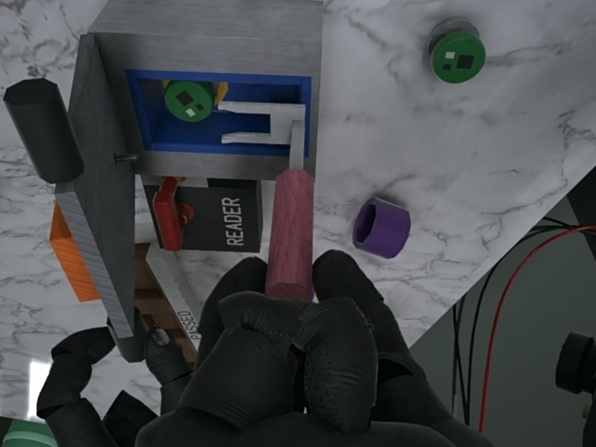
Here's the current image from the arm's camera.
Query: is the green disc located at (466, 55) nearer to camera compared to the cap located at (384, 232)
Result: Yes.
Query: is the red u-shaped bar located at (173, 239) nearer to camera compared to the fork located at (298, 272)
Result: No.
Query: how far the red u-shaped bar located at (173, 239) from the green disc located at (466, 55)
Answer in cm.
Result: Roughly 23.3 cm.
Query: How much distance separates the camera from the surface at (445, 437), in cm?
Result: Roughly 13.8 cm.
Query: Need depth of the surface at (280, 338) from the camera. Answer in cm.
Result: Roughly 13.7 cm.
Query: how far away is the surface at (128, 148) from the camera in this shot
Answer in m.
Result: Roughly 0.343 m.
